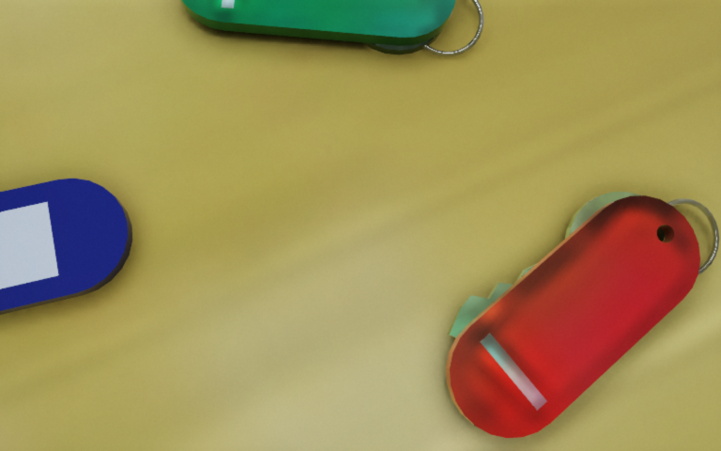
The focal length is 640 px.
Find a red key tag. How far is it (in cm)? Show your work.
Location: (603, 287)
Edges: (457, 408), (682, 198)
Apparent size = √((682 − 457)² + (408 − 198)²) = 308 px
True size ≈ 6.1 cm
Distance = focal length × true size / apparent size = 640 × 6.1 / 308 = 12.7 cm
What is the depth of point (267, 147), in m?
0.132
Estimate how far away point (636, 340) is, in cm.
12.0
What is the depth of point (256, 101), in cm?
13.4
